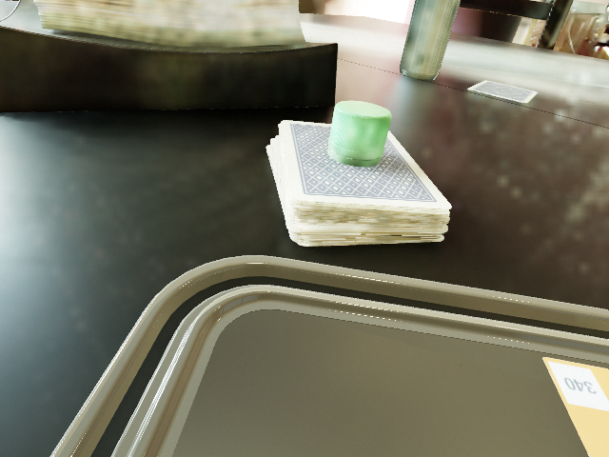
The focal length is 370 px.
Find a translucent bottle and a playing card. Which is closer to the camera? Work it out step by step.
Translucent bottle: pixel (434, 35), depth ≈ 40.4 cm
Playing card: pixel (319, 176), depth ≈ 14.8 cm
Depths: 14.8 < 40.4
Answer: playing card
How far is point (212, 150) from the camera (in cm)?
19.7
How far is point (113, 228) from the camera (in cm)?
13.1
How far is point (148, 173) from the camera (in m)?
0.167
